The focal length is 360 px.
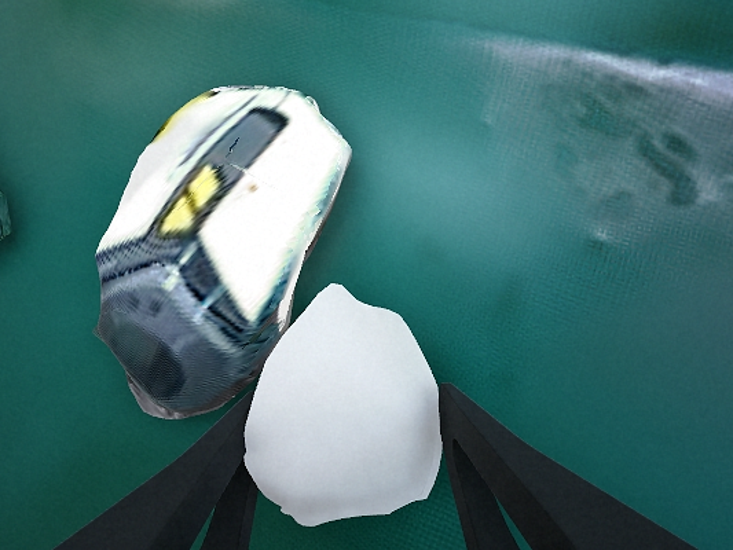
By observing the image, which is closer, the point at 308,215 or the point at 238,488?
the point at 238,488

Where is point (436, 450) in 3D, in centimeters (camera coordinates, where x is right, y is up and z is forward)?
(2.0, -5.1, 10.7)

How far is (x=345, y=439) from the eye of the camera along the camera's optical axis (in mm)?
90

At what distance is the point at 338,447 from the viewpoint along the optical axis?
8.9cm

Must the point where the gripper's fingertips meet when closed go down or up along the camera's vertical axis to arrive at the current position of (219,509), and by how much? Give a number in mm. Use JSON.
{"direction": "down", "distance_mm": 18}

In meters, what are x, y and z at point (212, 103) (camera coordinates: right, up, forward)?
(-0.053, 0.059, 0.120)

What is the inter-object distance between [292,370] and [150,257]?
0.053 m

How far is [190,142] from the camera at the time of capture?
0.358 feet

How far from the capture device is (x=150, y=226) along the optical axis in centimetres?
9.8

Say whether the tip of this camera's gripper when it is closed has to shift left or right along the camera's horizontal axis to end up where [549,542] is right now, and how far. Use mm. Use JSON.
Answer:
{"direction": "right", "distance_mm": 31}

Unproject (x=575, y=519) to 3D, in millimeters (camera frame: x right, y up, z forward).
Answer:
(29, -34, 52)

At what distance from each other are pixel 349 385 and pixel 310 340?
0.050 feet

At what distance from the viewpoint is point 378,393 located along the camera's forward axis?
0.093 m

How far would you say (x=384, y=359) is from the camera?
96 mm

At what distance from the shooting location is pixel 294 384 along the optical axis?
0.282ft

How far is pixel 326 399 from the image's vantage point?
0.287 ft

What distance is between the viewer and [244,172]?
107 mm

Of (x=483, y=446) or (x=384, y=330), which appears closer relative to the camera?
(x=483, y=446)

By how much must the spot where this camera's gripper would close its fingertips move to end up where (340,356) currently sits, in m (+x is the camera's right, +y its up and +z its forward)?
(-0.002, 0.017, -0.016)

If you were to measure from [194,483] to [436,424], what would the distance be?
0.226 ft

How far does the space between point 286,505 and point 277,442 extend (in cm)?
2.2

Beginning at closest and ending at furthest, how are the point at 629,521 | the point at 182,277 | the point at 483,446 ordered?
the point at 629,521 < the point at 483,446 < the point at 182,277

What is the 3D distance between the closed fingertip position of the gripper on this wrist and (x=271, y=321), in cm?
3.5

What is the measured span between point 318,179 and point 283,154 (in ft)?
0.045

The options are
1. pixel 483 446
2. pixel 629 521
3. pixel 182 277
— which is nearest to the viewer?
pixel 629 521

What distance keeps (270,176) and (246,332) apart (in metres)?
0.048

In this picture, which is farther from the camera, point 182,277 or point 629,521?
point 182,277
